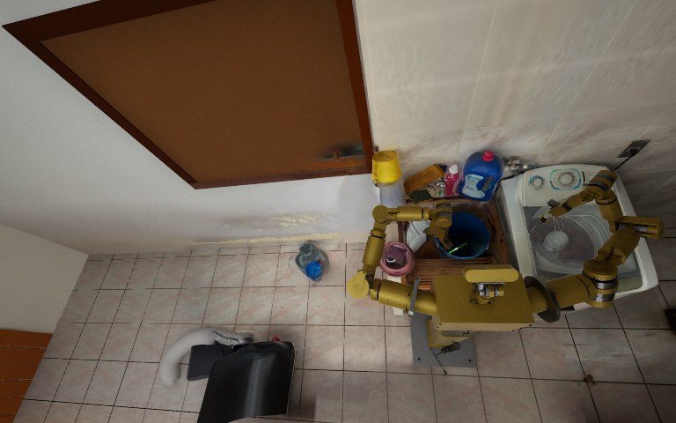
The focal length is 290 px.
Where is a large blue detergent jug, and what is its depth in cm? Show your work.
Pixel: (469, 185)
Opposite edges: (463, 170), (498, 181)
Size in pixels = √((498 − 463)² + (181 − 170)²) = 37 px
Physical size ≈ 19.2 cm
Distance = focal length × physical size ÷ size in pixels = 290 × 19.2 ÷ 37 = 150.5 cm
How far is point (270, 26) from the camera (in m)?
0.985
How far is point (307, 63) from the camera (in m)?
1.103
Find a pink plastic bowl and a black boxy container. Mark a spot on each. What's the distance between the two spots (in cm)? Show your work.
Pink plastic bowl: at (411, 256), depth ≈ 153.8 cm
Black boxy container: at (253, 380), depth ≈ 195.4 cm
Offset in the image plane ≈ 133.1 cm
Depth offset = 195.4 − 153.8 = 41.6 cm
Straight-line distance = √(offset in the image plane² + depth offset²) = √(133.1² + 41.6²) = 139.4 cm
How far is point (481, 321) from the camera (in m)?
0.999
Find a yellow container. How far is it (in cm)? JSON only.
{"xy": [385, 165], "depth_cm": 143.8}
